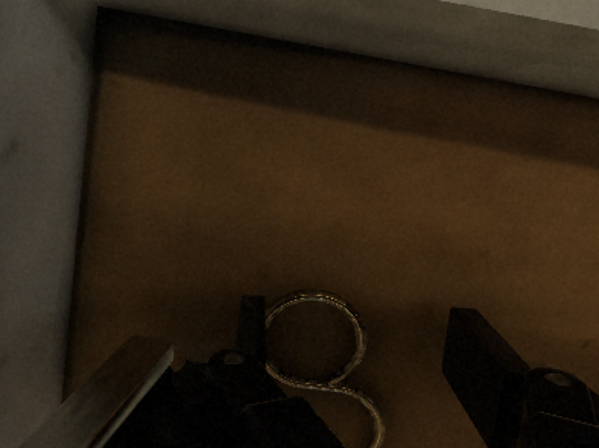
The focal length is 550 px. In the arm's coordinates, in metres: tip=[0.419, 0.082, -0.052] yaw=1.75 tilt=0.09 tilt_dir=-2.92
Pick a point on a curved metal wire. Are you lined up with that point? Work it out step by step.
Curved metal wire: pixel (379, 435)
Going straight down, the gripper lands at: (346, 316)
Gap right in the image ≈ 0.015 m
Gap up in the image ≈ -0.042 m
Image right, in the arm's axes = (cos(yaw), sin(yaw)) = (cos(1.75), sin(1.75)) = (-0.178, 0.984)
Image up, in the arm's axes = (-sin(yaw), cos(yaw)) = (-0.984, -0.178)
Move = gap right * image right + gap up * image up = 0.015 * (-0.178, 0.984) + (-0.042) * (-0.984, -0.178) = (0.039, 0.022) m
Target = tip + move = (0.419, 0.082) + (0.039, 0.022) = (0.458, 0.104) m
Length of the move = sqrt(0.039^2 + 0.022^2) = 0.045 m
Lined up (within 0.02 m)? 0.045 >= 0.02, so no
